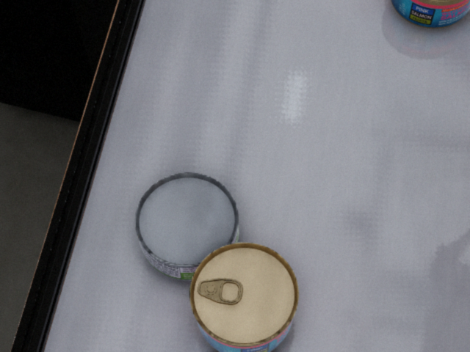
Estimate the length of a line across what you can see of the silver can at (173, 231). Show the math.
True size ≈ 8.8 cm
Endpoints: (144, 255), (226, 188)
Apparent size = sqrt((226 - 144)^2 + (255 - 188)^2) = 106 px
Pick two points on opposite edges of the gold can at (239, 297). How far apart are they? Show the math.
True size ≈ 8.5 cm
Endpoints: (189, 297), (298, 297)
Apparent size = 298 - 189 = 109 px
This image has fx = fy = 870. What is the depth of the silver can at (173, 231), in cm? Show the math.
Depth = focal length * true size / apparent size = 870 * 8.8 / 106 = 72.2 cm
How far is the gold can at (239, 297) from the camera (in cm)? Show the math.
Depth = focal length * true size / apparent size = 870 * 8.5 / 109 = 67.8 cm
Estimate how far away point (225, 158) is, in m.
0.778
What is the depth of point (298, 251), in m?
0.735
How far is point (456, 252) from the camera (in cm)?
73.1
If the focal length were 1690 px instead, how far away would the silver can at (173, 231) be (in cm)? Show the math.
Depth = focal length * true size / apparent size = 1690 * 8.8 / 106 = 140.3 cm
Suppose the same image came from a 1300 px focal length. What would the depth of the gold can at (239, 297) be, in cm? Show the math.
Depth = focal length * true size / apparent size = 1300 * 8.5 / 109 = 101.4 cm
